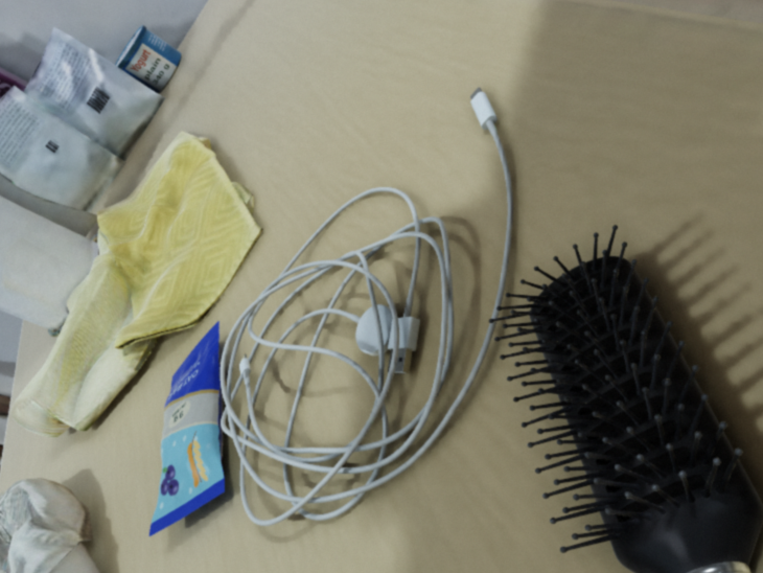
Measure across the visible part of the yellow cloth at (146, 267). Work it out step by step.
True size ≈ 29.0 cm
Edges: (29, 381), (236, 182)
Apparent size = √((236 − 29)² + (381 − 182)²) = 287 px
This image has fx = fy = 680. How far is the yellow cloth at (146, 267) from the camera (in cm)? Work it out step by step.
Depth = focal length × true size / apparent size = 680 × 29.0 / 287 = 68.7 cm
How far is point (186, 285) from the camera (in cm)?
60.0
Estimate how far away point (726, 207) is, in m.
0.247
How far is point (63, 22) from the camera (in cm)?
112.9
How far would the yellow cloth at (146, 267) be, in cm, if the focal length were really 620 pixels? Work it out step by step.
Depth = focal length × true size / apparent size = 620 × 29.0 / 287 = 62.6 cm
